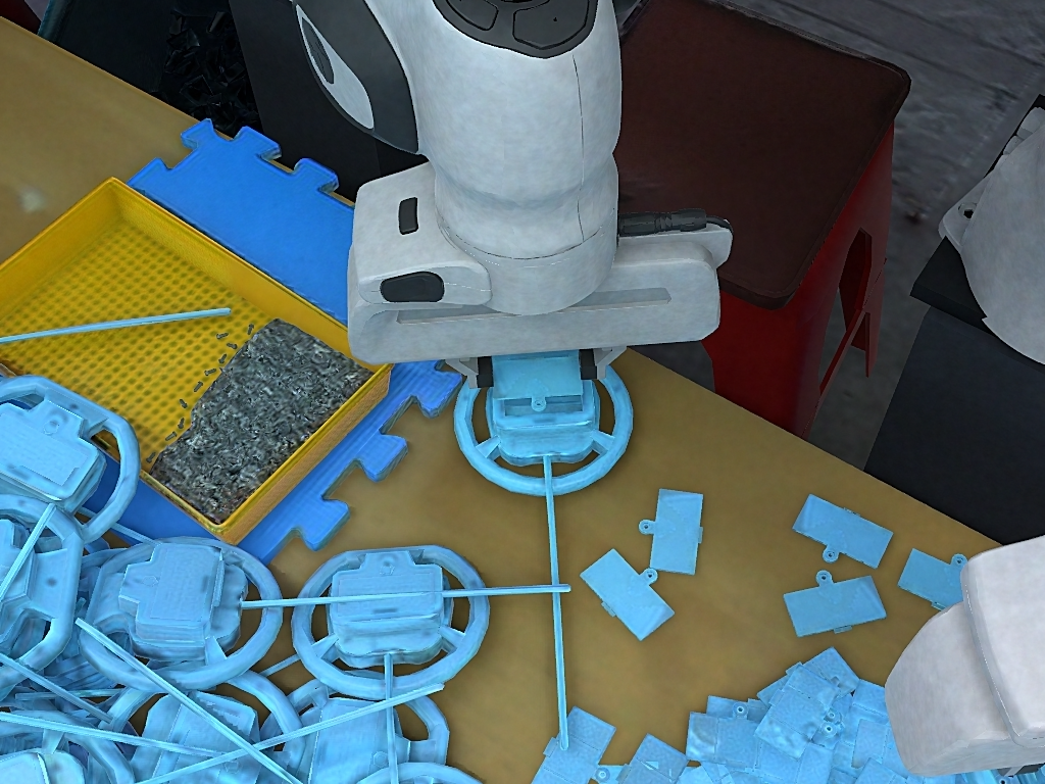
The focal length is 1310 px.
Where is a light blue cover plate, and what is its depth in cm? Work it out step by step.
Location: (555, 374)
Edge pixels: (494, 385), (582, 382)
Span in pixels = sqrt((582 - 494)^2 + (385 - 382)^2) = 88 px
True span: about 5.2 cm
Depth = focal length * true span / span in pixels = 1310 * 5.2 / 88 = 77.4 cm
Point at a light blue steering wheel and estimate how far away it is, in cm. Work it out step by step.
Location: (396, 621)
Edge pixels: (291, 630), (488, 616)
Span in pixels = sqrt((488 - 291)^2 + (630 - 616)^2) = 197 px
True span: about 10.7 cm
Depth = focal length * true span / span in pixels = 1310 * 10.7 / 197 = 71.2 cm
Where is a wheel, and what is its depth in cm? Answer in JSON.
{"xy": [244, 745], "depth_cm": 63.2}
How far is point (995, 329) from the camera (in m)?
0.827
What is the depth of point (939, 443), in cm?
93.8
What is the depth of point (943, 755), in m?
0.460
